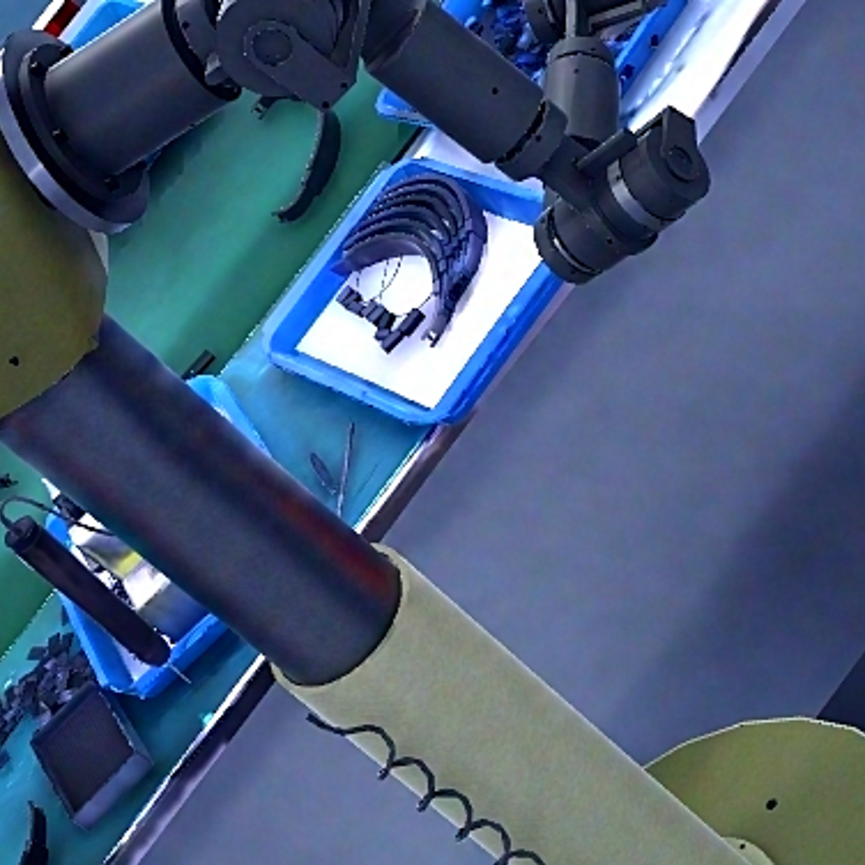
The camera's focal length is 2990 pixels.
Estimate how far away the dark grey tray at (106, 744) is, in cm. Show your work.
True size ≈ 10.5 cm
Opposite edges: (54, 791), (127, 718)
Apparent size = √((127 - 54)² + (791 - 718)²) = 103 px
Distance = focal length × true size / apparent size = 2990 × 10.5 / 103 = 304.8 cm
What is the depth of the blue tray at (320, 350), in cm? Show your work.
True size ≈ 27.9 cm
Opposite edges: (345, 397), (503, 182)
Apparent size = √((503 - 345)² + (397 - 182)²) = 267 px
Distance = focal length × true size / apparent size = 2990 × 27.9 / 267 = 312.4 cm
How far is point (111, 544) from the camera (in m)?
3.024
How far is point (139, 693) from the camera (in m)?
3.021
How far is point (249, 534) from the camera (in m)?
2.509
